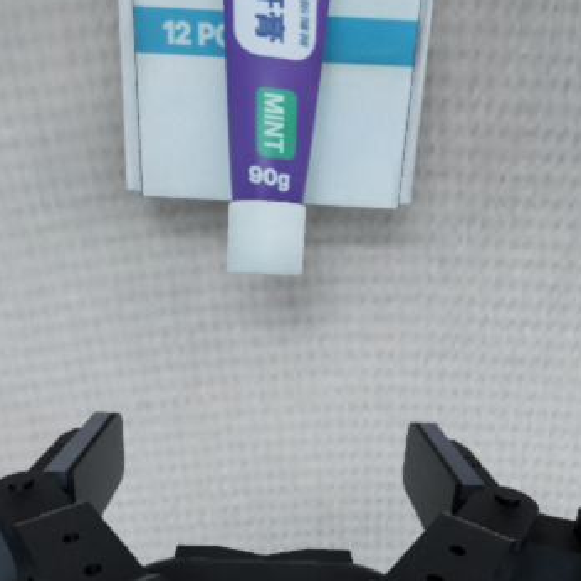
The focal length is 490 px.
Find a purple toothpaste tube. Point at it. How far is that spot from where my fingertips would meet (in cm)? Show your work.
Where the fingertips would meet: at (264, 438), depth ≈ 15.3 cm
Purple toothpaste tube: at (293, 5), depth ≈ 19.5 cm
Ahead = object depth − fingertip depth = 19.5 − 15.3 = 4.2 cm
Right of the fingertips ≈ 1.1 cm
Down from the fingertips ≈ -16.5 cm
Distance = √(ahead² + right² + down²) = √(4.2² + 1.1² + (-16.5)²) = 17.1 cm
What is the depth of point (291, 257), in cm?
20.6
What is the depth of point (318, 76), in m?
0.20
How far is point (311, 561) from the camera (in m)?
0.08
